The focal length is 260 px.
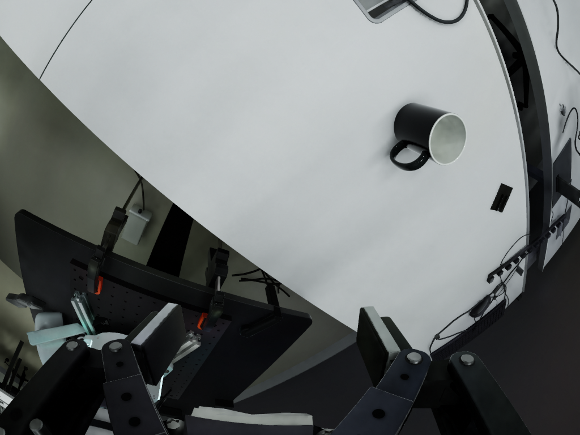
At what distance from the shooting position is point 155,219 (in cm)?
117.3

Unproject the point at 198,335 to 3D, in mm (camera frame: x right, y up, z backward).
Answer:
(-173, -222, -432)

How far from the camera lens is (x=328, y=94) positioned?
351 mm

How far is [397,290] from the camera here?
61.7cm

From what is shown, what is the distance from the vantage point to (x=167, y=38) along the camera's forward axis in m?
0.266

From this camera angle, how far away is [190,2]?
0.808 feet

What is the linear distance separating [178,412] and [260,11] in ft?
3.464

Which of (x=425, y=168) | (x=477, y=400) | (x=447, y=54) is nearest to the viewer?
(x=477, y=400)

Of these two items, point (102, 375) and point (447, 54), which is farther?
point (447, 54)

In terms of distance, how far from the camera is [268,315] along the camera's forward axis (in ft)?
1.487

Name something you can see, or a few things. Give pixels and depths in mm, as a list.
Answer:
- long black bar [551, 229]: 682 mm
- keyboard [483, 324]: 923 mm
- small flat black rectangle [502, 201]: 540 mm
- black mug [430, 134]: 305 mm

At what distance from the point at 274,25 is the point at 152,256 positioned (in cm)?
47.4

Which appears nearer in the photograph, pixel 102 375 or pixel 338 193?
pixel 102 375

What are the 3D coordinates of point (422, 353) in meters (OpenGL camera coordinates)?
(0.044, -0.045, -0.069)

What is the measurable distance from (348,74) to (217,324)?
1.544 feet

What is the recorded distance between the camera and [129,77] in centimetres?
28.0

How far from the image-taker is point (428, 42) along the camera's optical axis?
0.322 metres

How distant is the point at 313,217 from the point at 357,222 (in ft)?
0.296
